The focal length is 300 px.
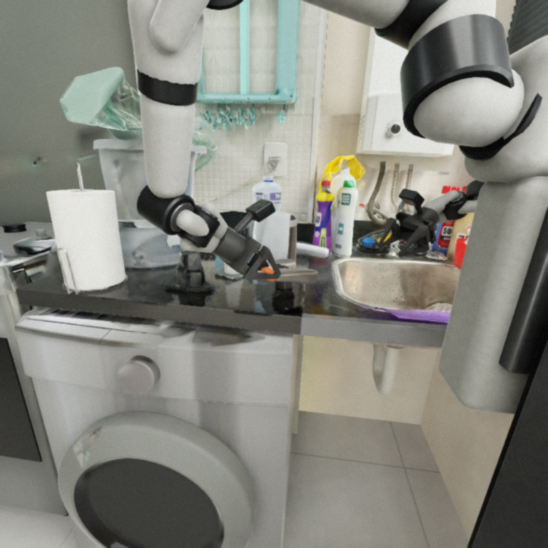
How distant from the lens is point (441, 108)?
0.286 meters

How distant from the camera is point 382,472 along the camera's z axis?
130.5 cm

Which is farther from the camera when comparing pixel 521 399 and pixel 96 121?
pixel 96 121

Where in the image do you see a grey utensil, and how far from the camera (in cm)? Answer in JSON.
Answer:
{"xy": [305, 277], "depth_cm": 65.2}

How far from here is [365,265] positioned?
3.511ft

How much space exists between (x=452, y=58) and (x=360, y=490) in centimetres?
144.9

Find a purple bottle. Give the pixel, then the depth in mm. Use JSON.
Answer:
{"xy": [325, 239], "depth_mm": 1060}

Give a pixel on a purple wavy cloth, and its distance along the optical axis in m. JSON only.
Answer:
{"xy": [445, 317], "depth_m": 0.588}

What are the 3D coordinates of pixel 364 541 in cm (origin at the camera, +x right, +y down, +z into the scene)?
(31.5, 93.5, 105.7)

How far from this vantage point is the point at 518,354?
32.9cm

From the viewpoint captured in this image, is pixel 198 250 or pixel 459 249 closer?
pixel 198 250

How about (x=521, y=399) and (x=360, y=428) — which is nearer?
(x=521, y=399)

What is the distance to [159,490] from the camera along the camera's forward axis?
68.3 centimetres

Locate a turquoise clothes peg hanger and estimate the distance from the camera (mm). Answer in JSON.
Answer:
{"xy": [290, 71], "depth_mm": 934}

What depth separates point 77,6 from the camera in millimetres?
1111

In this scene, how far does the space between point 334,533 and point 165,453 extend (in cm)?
84.6

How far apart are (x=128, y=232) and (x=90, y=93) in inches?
11.89

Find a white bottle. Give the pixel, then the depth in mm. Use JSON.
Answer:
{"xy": [346, 223], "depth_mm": 1038}

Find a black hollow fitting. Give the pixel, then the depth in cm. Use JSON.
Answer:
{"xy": [188, 276], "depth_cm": 68.1}

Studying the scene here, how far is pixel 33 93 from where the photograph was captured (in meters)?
1.229

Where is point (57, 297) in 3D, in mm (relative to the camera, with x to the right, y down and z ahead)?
(-474, 51, 663)

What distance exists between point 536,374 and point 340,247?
30.99 inches

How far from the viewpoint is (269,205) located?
0.554 m
